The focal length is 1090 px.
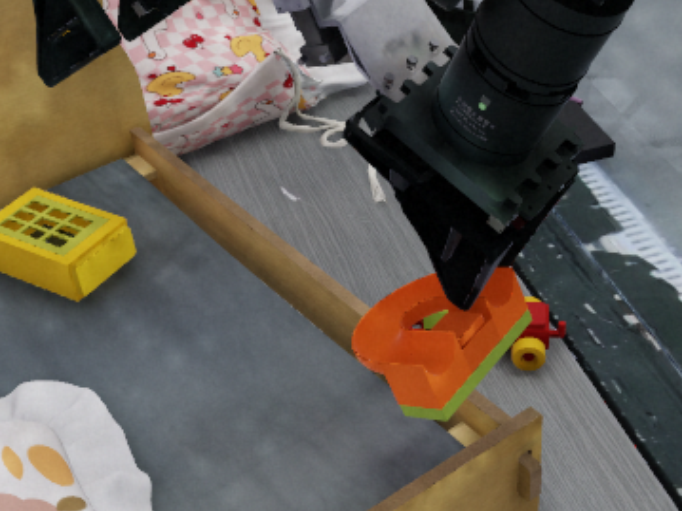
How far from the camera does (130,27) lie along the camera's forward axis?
0.82 metres

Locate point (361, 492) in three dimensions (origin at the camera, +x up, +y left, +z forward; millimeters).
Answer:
(-141, -12, 642)

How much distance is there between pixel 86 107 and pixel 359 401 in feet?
1.25

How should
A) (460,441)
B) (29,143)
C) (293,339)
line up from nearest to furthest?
(460,441) → (293,339) → (29,143)

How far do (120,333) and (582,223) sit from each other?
0.42 meters

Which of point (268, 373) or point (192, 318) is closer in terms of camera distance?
point (268, 373)

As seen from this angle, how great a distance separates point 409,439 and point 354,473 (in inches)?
1.68

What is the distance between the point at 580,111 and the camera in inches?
42.65

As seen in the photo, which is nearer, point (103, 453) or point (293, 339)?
point (103, 453)

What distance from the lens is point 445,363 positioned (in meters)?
0.58

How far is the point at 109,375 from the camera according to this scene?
29.89 inches

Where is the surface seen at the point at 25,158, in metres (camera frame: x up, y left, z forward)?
(0.078, 0.257, 0.917)

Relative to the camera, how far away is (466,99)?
0.51 metres

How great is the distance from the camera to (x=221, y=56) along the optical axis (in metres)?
1.10

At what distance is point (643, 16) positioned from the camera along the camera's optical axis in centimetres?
127.0

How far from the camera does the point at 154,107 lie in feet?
3.44

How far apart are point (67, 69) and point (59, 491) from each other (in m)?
0.28
